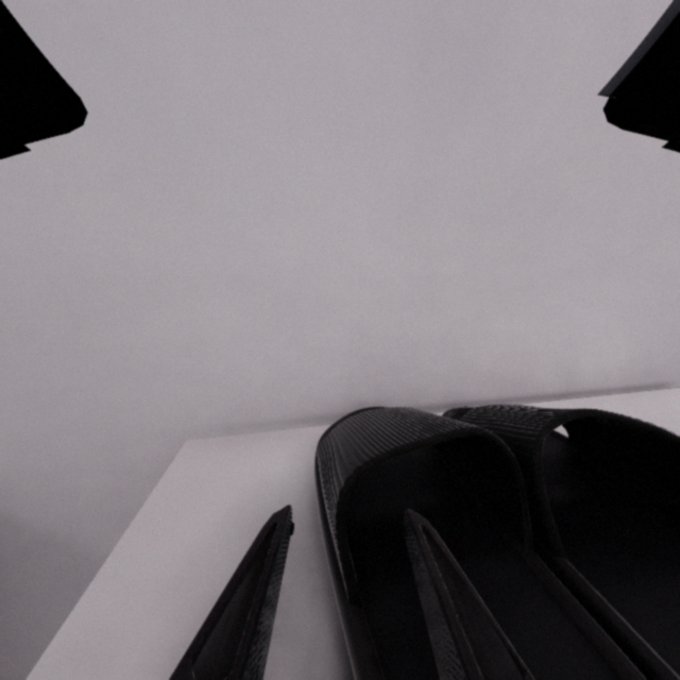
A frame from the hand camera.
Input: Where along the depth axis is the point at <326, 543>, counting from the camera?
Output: 130 mm.
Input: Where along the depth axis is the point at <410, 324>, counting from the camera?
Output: 262 mm.
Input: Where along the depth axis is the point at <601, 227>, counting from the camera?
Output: 283 mm.
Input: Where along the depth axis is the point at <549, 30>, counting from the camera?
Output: 235 mm.
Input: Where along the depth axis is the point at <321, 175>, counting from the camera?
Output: 222 mm.
